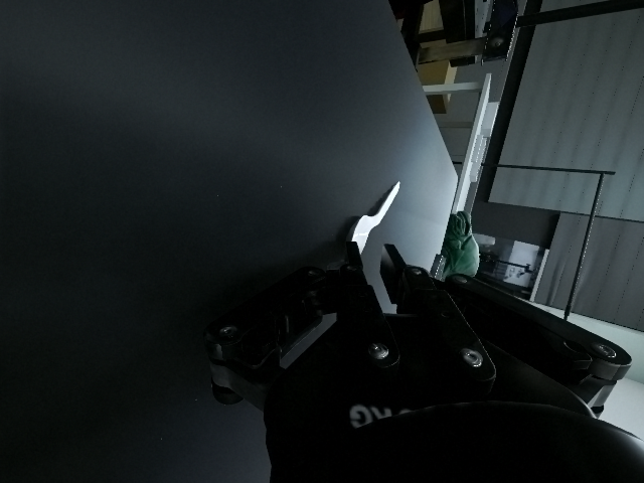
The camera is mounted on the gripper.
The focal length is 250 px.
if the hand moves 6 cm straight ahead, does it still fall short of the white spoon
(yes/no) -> no
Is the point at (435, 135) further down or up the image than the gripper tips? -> up
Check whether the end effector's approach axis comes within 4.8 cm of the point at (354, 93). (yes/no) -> no
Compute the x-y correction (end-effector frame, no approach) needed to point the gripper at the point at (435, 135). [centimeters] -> right: 13.4, then up: 8.1
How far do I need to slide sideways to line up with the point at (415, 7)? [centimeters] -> right: 8.5
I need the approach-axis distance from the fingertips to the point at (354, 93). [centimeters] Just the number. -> 2.6
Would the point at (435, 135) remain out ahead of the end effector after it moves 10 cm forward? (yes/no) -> yes
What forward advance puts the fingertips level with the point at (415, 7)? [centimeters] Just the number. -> 27.9
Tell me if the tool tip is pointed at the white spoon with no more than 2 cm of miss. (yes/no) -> yes
